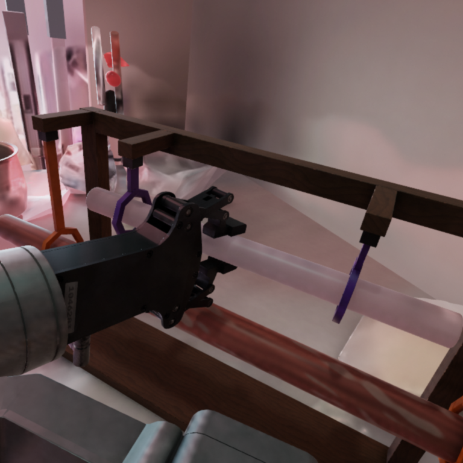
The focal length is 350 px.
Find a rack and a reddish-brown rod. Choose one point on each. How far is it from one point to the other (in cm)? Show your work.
Rack: at (421, 204), depth ~ 23.5 cm
Reddish-brown rod: at (428, 425), depth ~ 23.2 cm
Difference across the image ~ 14.7 cm
Depth difference = 23.5 - 23.2 = 0.3 cm
Total distance = sqrt(difference across the image**2 + depth difference**2) = sqrt(14.7**2 + 0.3**2) = 14.7 cm
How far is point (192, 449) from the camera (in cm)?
9.7
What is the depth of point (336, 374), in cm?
25.7
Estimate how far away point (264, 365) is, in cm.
27.4
